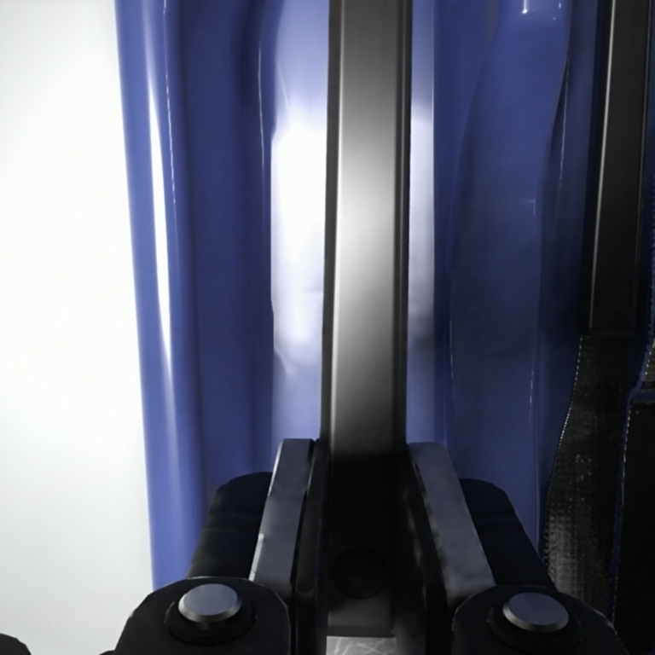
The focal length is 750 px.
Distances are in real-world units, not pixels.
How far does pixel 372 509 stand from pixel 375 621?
0.01 metres

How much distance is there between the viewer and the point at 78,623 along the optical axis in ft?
0.69

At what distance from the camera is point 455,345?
177 millimetres

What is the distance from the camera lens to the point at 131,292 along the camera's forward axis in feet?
0.62

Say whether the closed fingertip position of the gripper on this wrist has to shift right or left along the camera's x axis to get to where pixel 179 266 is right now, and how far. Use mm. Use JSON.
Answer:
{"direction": "left", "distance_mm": 31}

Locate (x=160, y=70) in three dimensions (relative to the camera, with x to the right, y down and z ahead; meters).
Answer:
(-0.029, -0.045, 0.130)

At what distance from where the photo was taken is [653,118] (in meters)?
0.17

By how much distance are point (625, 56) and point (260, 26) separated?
0.261 ft

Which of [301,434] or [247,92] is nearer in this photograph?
[247,92]

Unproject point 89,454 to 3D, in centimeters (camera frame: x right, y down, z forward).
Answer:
(-6.4, 3.4, 19.9)

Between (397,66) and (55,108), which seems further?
(55,108)

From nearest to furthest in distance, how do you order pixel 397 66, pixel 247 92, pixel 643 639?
pixel 397 66 < pixel 247 92 < pixel 643 639

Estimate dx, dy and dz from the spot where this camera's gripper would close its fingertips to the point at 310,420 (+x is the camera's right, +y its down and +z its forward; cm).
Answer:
(-0.8, -0.1, 8.9)

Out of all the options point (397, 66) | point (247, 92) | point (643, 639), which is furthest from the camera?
point (643, 639)

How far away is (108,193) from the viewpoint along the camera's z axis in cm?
18.3

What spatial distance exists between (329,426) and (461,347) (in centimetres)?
9.0

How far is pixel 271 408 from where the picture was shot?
19.1 cm

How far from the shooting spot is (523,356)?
177 millimetres

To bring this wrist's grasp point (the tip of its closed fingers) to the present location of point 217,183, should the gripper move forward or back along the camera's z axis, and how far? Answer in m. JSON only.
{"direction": "forward", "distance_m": 0.051}

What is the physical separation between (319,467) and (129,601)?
146 mm

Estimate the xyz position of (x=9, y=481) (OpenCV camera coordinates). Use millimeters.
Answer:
(-86, 42, 203)

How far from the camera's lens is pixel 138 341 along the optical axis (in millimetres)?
144

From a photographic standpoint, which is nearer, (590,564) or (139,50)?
(139,50)

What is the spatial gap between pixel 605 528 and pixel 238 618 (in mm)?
154

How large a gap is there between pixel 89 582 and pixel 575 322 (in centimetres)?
14.7

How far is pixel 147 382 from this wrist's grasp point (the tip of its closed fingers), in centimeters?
5.9

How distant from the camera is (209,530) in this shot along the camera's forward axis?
0.08 m
